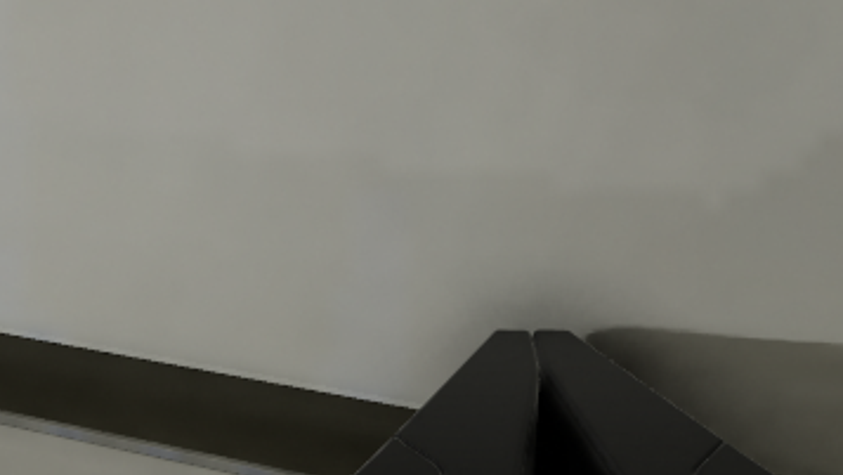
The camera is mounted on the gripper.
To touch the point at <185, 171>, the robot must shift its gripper 42 mm to the left, 19 mm up and 17 mm forward.
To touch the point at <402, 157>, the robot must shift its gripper 15 mm to the left, 23 mm up and 10 mm forward.
